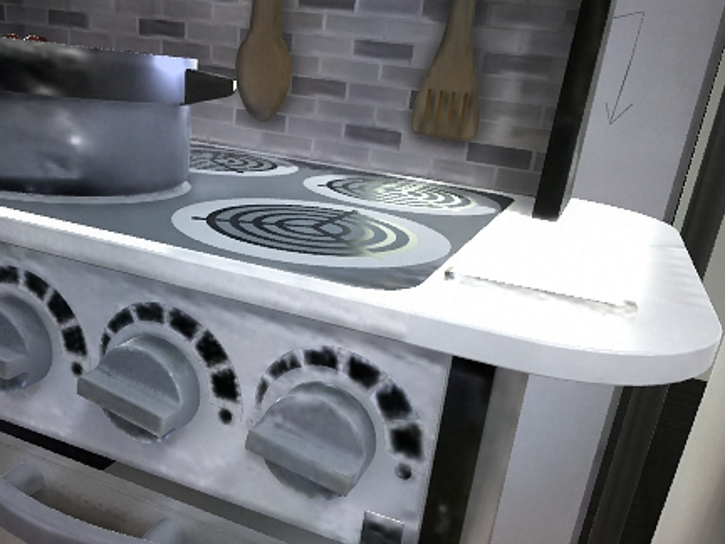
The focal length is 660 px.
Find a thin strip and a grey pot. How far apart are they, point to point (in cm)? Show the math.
Thin strip: at (611, 304), depth ≈ 20.9 cm
Grey pot: at (27, 101), depth ≈ 26.3 cm
Gap across the image ≈ 22.5 cm
Depth gap = 26.3 − 20.9 = 5.4 cm
Straight-line distance = √(gap across the image² + depth gap²) = √(22.5² + 5.4²) = 23.1 cm
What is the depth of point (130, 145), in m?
0.29
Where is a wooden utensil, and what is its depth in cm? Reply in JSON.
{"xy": [445, 88], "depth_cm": 43.3}
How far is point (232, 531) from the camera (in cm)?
27.2
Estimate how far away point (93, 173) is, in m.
0.28
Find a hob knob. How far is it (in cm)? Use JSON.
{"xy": [9, 340], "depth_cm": 26.5}
